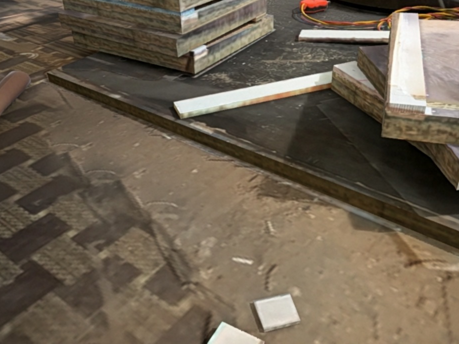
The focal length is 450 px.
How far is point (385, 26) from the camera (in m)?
0.661
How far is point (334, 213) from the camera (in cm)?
34.6
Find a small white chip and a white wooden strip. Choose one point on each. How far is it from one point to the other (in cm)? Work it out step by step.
Small white chip: pixel (286, 313), depth ≈ 26.7 cm
White wooden strip: pixel (287, 85), depth ≈ 48.9 cm
Offset across the image ≈ 16.9 cm
Depth offset = 48.9 − 26.7 = 22.2 cm
Distance = √(offset across the image² + depth offset²) = √(16.9² + 22.2²) = 27.9 cm
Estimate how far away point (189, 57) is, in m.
0.522
